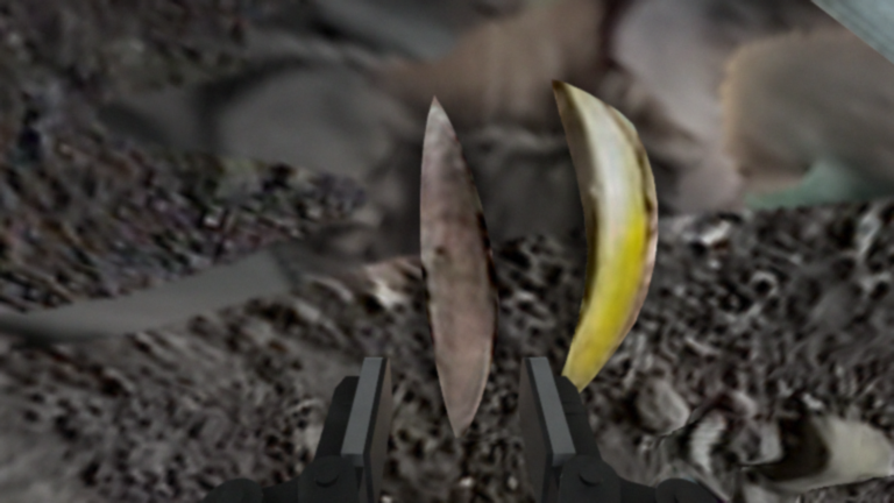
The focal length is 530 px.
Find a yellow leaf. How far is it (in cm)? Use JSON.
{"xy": [610, 260], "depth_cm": 17.8}
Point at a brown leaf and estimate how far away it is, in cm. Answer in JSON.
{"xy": [453, 291], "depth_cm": 18.5}
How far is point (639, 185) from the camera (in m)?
0.177
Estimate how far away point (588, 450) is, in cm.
12.5
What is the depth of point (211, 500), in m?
0.107
